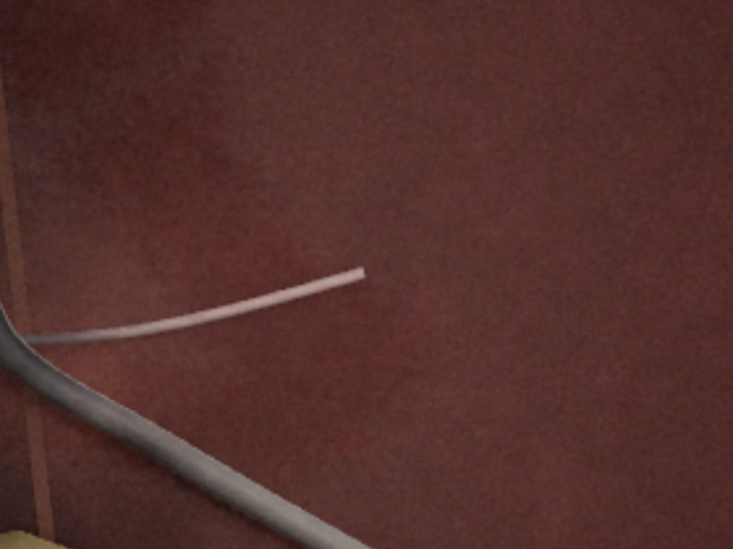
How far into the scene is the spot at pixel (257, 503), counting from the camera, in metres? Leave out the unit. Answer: 1.43
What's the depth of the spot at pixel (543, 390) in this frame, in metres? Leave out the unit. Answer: 1.47
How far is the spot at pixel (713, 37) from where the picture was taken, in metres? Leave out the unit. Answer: 1.52
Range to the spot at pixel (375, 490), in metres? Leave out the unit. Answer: 1.45
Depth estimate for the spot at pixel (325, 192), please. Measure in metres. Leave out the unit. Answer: 1.48
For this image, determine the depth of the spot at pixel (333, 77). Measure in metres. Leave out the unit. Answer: 1.50
